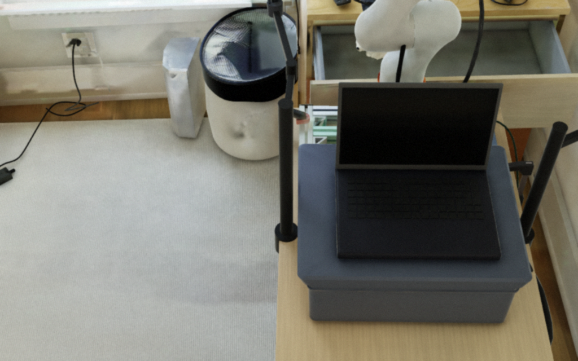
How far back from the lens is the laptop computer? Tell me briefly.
The camera sees the laptop computer at a depth of 185cm.

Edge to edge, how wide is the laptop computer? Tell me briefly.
The true width of the laptop computer is 35cm.

